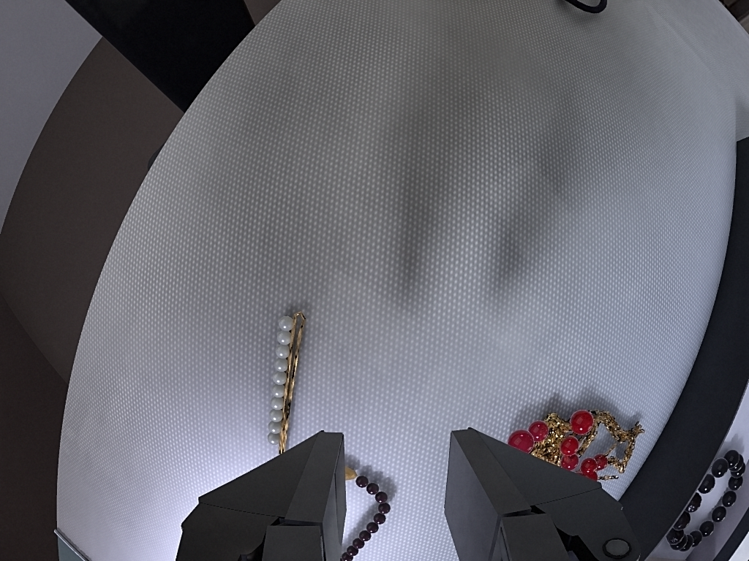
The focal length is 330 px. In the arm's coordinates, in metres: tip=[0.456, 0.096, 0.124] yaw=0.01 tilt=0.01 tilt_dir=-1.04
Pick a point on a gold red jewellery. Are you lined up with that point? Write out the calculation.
Gold red jewellery: pixel (536, 432)
Spot straight below the gripper: (388, 411)
Offset right in the picture ≈ 0.061 m
Offset up in the picture ≈ -0.011 m
Picture right, in the arm's axes = (cos(yaw), sin(yaw)) = (cos(0.01), sin(0.01)) = (1.000, 0.010)
Picture up, in the arm's axes = (-sin(yaw), cos(yaw)) = (-0.010, 1.000)
Move = offset right · picture right + offset up · picture up = 0.061 · (1.000, 0.010) + (-0.011) · (-0.010, 1.000) = (0.061, -0.010) m
Goal = tip + move = (0.456, 0.096) + (0.061, -0.010) = (0.517, 0.086) m
Distance to move = √(0.061² + (-0.010)²) = 0.062 m
Lined up (within 0.02 m)? 0.062 ≥ 0.02, so no
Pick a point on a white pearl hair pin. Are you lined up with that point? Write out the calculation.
White pearl hair pin: pixel (285, 336)
Spot straight below the gripper: (388, 411)
Offset right in the picture ≈ -0.039 m
Offset up in the picture ≈ 0.031 m
Picture right, in the arm's axes = (cos(yaw), sin(yaw)) = (cos(0.01), sin(0.01)) = (1.000, 0.010)
Picture up, in the arm's axes = (-sin(yaw), cos(yaw)) = (-0.010, 1.000)
Move = offset right · picture right + offset up · picture up = -0.039 · (1.000, 0.010) + 0.031 · (-0.010, 1.000) = (-0.039, 0.031) m
Goal = tip + move = (0.456, 0.096) + (-0.039, 0.031) = (0.417, 0.127) m
Distance to move = √((-0.039)² + 0.031²) = 0.050 m
Lined up (within 0.02 m)? 0.050 ≥ 0.02, so no
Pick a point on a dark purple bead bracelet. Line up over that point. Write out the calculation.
Dark purple bead bracelet: pixel (378, 518)
Spot straight below the gripper: (388, 411)
Offset right in the picture ≈ -0.003 m
Offset up in the picture ≈ -0.048 m
Picture right, in the arm's axes = (cos(yaw), sin(yaw)) = (cos(0.01), sin(0.01)) = (1.000, 0.010)
Picture up, in the arm's axes = (-sin(yaw), cos(yaw)) = (-0.010, 1.000)
Move = offset right · picture right + offset up · picture up = -0.003 · (1.000, 0.010) + (-0.048) · (-0.010, 1.000) = (-0.003, -0.048) m
Goal = tip + move = (0.456, 0.096) + (-0.003, -0.048) = (0.453, 0.048) m
Distance to move = √((-0.003)² + (-0.048)²) = 0.048 m
Lined up to begin with (within 0.02 m)? 0.048 ≥ 0.02, so no
